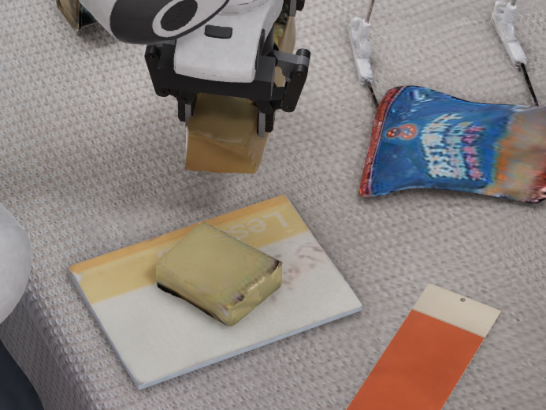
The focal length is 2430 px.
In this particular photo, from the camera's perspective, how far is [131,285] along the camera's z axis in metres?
2.087

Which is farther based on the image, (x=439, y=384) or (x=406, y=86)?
(x=406, y=86)

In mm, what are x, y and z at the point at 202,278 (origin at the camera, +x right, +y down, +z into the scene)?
(-60, 62, 2058)

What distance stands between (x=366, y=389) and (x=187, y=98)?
0.286m

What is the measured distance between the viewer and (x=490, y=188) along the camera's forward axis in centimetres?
218.5

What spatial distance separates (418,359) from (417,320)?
0.146ft

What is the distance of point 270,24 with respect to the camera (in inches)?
75.65

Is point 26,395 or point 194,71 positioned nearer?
point 194,71

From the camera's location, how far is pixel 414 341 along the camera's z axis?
6.779 ft

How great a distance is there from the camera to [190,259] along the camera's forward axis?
2.072m

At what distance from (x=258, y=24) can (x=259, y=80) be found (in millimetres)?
44

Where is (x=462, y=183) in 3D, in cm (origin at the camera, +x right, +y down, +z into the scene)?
(17.1, -1.9, 218.5)

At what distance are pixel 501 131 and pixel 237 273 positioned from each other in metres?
0.311

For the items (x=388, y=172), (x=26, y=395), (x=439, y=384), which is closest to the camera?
(x=439, y=384)

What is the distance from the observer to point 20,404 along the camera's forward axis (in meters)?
2.456

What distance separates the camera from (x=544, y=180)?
2196 millimetres

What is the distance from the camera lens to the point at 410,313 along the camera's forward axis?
208.9 cm
